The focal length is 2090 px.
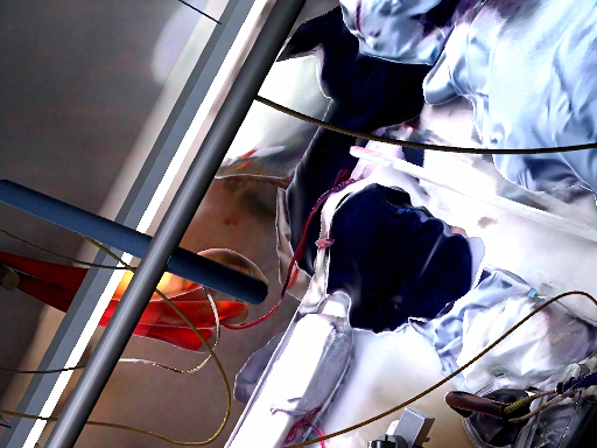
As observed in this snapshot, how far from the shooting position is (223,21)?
13.221ft

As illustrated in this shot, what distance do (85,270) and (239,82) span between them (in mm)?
1614

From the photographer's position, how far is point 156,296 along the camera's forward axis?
422.6 cm

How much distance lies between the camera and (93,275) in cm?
403.0

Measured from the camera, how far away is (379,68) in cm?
448.7

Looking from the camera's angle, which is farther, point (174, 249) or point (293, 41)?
point (293, 41)

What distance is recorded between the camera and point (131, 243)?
299.6cm

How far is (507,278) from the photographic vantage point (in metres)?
4.144

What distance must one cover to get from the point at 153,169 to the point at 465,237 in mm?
685

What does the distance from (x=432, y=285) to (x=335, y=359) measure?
0.259 m

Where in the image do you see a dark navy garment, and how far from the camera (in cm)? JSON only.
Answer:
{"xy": [369, 260], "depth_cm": 434.1}

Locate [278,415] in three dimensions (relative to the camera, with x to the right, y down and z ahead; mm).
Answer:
(-43, 400, 4364)

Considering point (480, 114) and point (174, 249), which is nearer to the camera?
point (174, 249)

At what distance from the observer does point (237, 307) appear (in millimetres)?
4519

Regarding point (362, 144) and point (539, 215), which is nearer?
point (539, 215)

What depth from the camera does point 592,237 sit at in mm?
4058

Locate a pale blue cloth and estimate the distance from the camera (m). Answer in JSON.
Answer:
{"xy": [452, 328], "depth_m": 4.193}

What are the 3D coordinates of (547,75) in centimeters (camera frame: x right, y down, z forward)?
(49.8, -29.8, 418.9)

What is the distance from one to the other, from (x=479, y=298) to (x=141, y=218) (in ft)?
2.275

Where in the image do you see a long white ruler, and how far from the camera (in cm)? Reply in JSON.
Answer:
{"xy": [384, 160], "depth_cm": 441.1}
